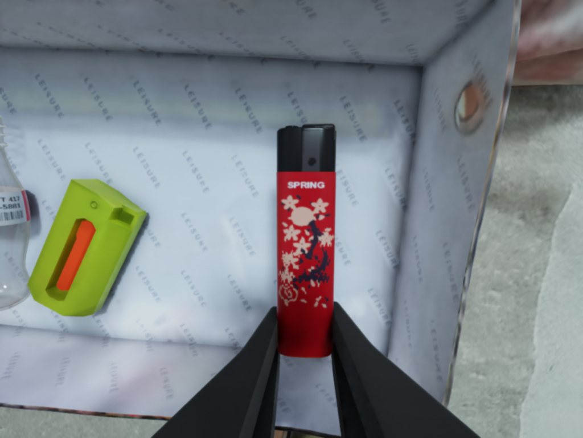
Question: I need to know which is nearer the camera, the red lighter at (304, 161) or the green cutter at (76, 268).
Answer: red lighter

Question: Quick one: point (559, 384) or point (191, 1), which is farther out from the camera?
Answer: point (559, 384)

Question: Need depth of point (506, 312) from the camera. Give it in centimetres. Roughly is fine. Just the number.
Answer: 16

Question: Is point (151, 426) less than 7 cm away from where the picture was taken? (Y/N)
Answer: N.

